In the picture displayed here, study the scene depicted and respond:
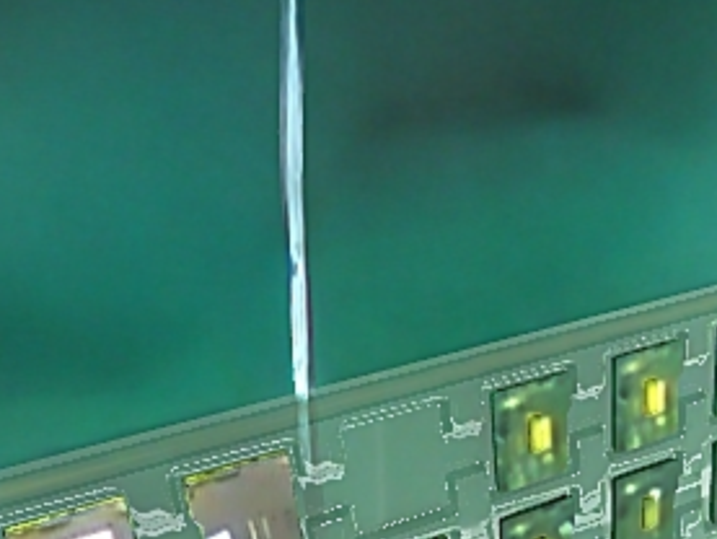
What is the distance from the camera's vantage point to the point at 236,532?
177mm

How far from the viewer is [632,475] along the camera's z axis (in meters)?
0.218

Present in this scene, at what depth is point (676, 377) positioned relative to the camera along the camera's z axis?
0.216 m

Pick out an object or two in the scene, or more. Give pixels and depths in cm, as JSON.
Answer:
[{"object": "clear plastic module tray", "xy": [376, 472], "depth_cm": 19.3}]

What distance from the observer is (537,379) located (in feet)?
0.658

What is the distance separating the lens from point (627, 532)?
0.730 feet

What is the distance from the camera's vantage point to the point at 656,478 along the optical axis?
222 mm
